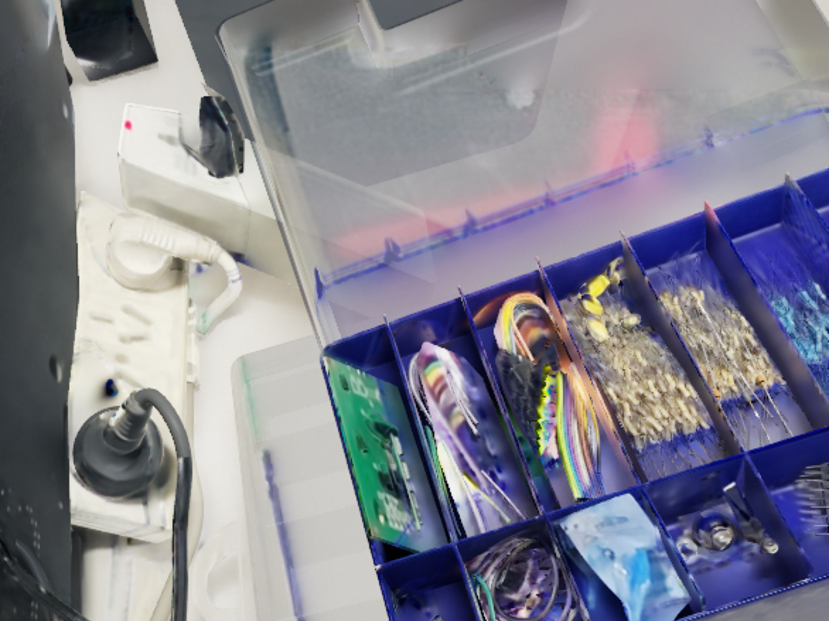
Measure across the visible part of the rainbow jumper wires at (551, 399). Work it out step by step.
Actual size ~ 2.9 cm
Edge pixels: (513, 416), (585, 385)
Size in the image = sqrt((585 - 513)**2 + (416 - 385)**2) = 78 px
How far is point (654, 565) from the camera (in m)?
0.385
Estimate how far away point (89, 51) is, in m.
0.786
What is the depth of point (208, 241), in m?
0.614
